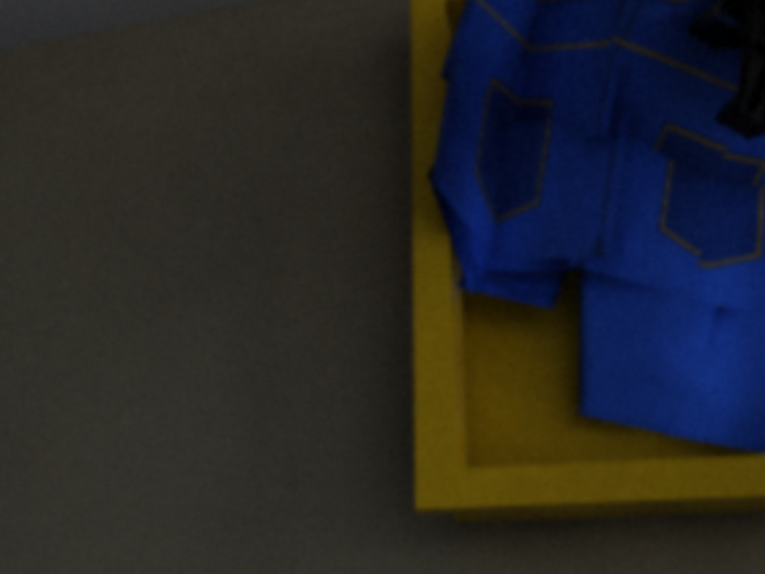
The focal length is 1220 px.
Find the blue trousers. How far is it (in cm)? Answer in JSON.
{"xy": [681, 288], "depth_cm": 70.0}
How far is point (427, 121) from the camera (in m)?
0.749
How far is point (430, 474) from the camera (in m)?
0.653
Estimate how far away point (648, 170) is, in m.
0.710
